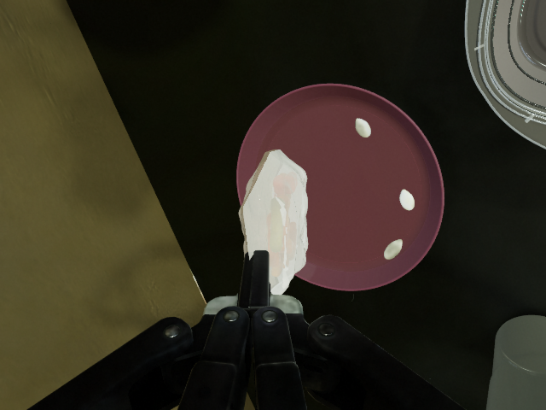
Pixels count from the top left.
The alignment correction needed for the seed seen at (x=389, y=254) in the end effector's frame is 11.1 cm right and 8.1 cm down.
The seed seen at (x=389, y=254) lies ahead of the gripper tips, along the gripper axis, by 12.7 cm.
